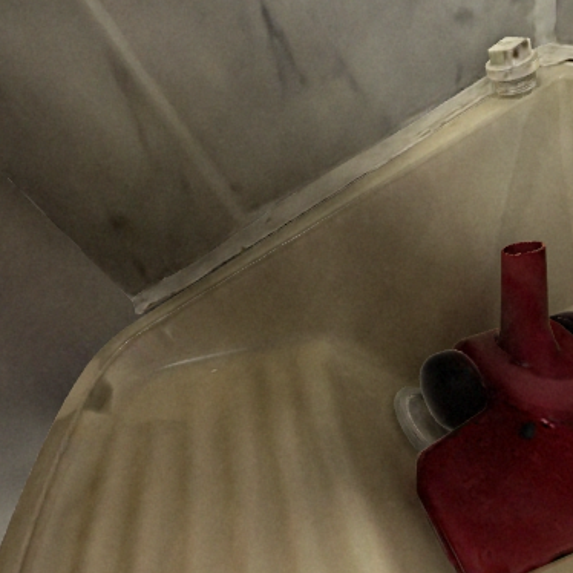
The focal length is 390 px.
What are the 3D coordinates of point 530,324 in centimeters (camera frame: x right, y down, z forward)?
(15.7, 2.4, 23.1)

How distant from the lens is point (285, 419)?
23.6 cm

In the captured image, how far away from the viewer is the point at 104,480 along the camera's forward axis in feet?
0.732

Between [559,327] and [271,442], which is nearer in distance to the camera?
[271,442]

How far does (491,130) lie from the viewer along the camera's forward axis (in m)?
0.243

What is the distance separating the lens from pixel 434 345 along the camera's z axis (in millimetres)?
315

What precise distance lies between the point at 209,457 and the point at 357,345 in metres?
0.139

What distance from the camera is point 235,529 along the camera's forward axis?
0.619 feet

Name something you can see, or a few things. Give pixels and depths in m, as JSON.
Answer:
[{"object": "small white plug", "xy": [510, 57], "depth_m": 0.225}]

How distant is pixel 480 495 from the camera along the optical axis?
0.623 feet

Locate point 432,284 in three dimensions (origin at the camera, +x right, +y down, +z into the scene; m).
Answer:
(0.114, -0.001, 0.289)

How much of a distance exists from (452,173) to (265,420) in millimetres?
202

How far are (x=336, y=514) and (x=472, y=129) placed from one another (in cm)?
24.0

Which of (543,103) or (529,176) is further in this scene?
(529,176)

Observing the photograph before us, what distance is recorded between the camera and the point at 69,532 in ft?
0.667

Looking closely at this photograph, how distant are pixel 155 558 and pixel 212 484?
0.039 m

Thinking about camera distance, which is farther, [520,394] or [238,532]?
[520,394]

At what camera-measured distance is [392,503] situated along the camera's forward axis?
0.197 m
